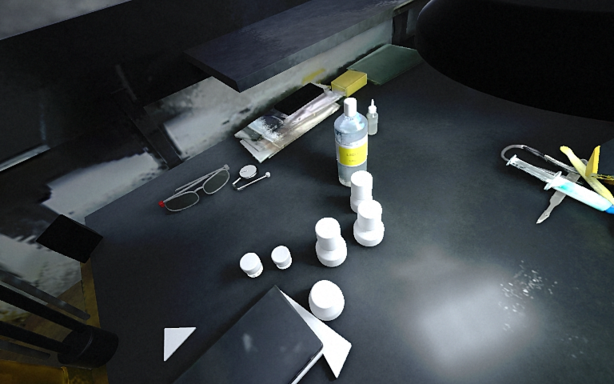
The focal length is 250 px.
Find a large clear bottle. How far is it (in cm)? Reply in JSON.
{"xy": [356, 146], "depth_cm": 34.3}
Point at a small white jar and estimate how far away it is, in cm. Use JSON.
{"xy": [320, 300], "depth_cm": 26.9}
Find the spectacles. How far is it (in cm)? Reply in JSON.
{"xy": [179, 202], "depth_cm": 42.2}
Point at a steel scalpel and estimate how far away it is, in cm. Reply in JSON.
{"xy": [556, 198], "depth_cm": 32.8}
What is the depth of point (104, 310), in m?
0.34
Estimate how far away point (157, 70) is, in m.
0.48
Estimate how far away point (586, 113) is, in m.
0.11
